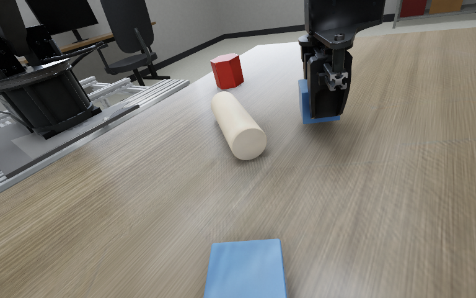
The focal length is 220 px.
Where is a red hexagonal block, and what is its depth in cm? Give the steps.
Pixel: (225, 63)
Edge pixels: (223, 54), (230, 88)
Span in pixels = √((230 − 223)² + (88 − 54)²) = 35 px
Real span ≈ 5.3 cm
Distance = focal length × real span / span in pixels = 220 × 5.3 / 35 = 33.3 cm
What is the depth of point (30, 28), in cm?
30.0
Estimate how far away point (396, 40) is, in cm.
35.6
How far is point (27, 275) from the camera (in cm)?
14.1
